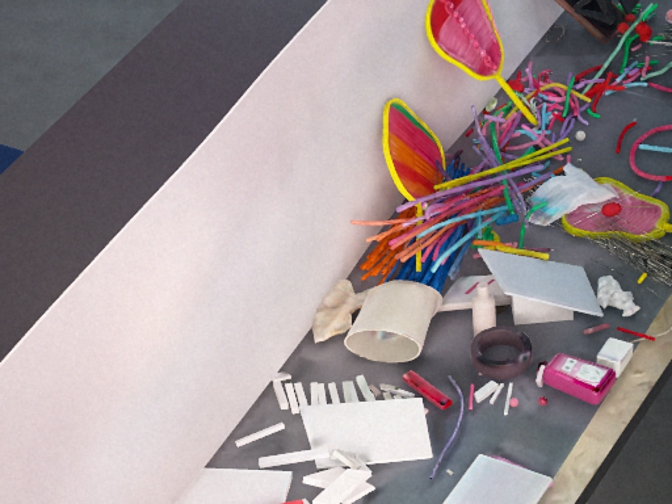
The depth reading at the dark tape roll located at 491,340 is 12.4 feet.
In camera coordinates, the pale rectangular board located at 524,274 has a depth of 12.4 feet.
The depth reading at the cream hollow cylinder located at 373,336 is 12.5 feet.
